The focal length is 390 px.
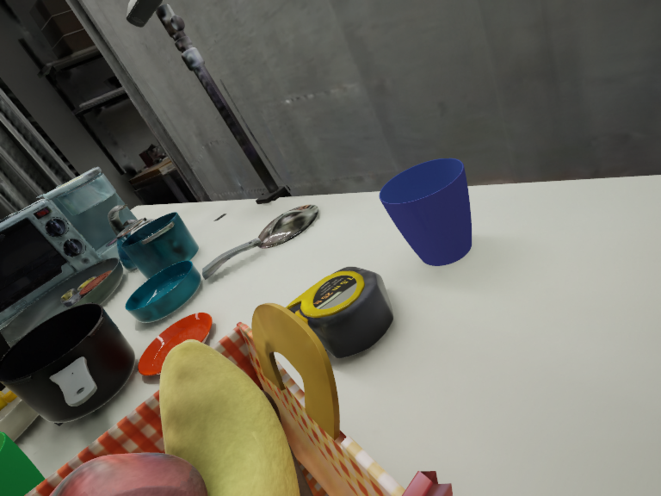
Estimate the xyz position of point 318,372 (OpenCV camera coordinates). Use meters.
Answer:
(-0.005, 0.045, 0.141)

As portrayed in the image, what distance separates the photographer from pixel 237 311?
475 mm

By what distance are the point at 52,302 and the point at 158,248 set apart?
14.91 inches

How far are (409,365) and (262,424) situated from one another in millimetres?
155

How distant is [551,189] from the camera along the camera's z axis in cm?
38.9

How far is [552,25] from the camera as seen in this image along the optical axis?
0.568m

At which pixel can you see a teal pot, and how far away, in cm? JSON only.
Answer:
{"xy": [153, 243], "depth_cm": 67.1}

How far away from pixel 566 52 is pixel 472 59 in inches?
5.71

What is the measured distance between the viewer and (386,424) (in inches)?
10.03

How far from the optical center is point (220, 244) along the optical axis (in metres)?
0.718

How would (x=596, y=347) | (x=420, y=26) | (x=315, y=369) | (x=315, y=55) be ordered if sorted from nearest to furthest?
(x=315, y=369) < (x=596, y=347) < (x=420, y=26) < (x=315, y=55)

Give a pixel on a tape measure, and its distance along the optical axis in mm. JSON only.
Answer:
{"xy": [342, 323], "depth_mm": 300}

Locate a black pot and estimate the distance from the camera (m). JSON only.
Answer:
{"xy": [79, 344], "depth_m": 0.396}

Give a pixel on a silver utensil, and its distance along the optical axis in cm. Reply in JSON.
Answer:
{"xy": [272, 232], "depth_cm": 61.5}

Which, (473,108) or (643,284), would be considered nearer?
(643,284)

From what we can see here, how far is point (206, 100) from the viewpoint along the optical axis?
1.314 meters

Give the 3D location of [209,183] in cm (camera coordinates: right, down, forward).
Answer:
(-53.5, -28.4, 172.5)

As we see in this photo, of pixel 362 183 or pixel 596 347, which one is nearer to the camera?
pixel 596 347

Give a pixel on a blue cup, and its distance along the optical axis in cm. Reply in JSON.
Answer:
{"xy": [416, 195], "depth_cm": 39.1}

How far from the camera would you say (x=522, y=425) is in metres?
0.216

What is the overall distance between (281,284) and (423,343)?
226 millimetres

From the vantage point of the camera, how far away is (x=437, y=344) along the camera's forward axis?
0.953 feet

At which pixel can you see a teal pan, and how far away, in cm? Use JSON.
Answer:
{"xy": [164, 298], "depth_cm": 53.7}
